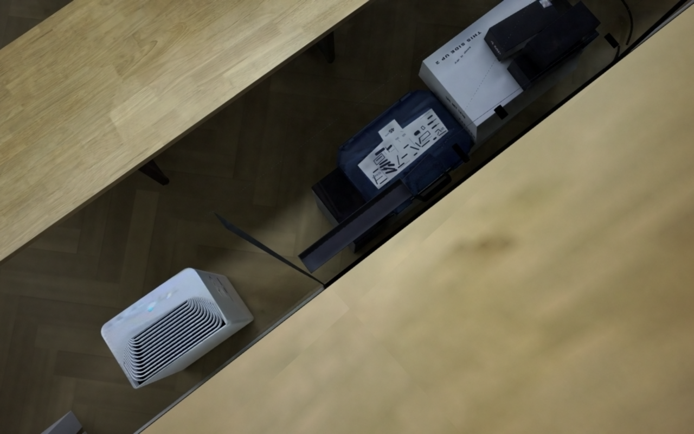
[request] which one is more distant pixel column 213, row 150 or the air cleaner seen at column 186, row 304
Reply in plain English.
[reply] Comparing the air cleaner seen at column 186, row 304 and pixel column 213, row 150, the more distant object is pixel column 213, row 150.
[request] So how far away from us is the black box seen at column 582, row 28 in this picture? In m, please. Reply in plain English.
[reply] The black box seen at column 582, row 28 appears at a camera distance of 1.71 m.
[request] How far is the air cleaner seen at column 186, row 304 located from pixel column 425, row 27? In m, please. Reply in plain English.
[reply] Between the air cleaner seen at column 186, row 304 and pixel column 425, row 27, the distance is 1.45 m.
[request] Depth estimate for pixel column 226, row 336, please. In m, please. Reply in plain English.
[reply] The photo places pixel column 226, row 336 at a depth of 2.16 m.
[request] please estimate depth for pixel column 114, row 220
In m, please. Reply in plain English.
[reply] As far as I can tell, pixel column 114, row 220 is 2.35 m from the camera.
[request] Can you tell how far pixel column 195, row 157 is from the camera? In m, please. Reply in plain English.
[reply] The photo places pixel column 195, row 157 at a depth of 2.38 m.
